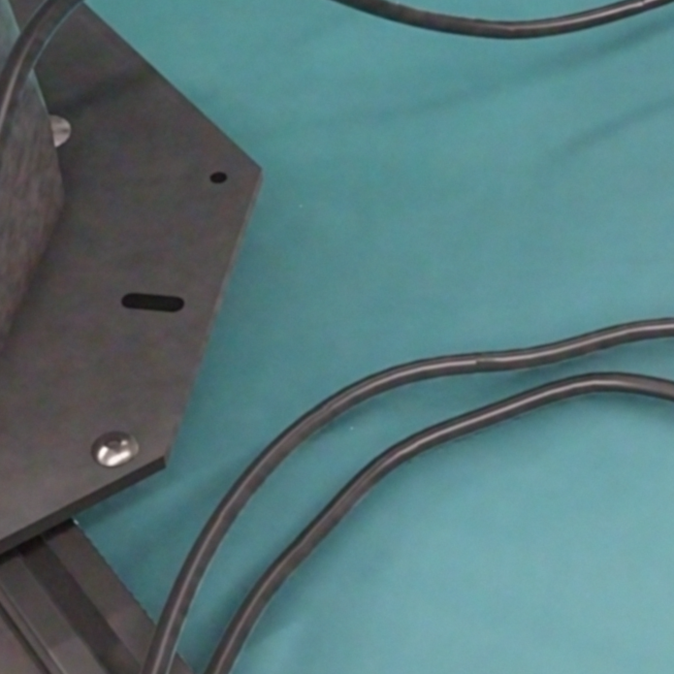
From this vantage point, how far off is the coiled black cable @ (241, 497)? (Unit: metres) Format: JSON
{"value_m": 0.387}
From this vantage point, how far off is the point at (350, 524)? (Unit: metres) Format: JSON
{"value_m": 0.419}
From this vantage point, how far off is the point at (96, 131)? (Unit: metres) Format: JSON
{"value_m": 0.452}
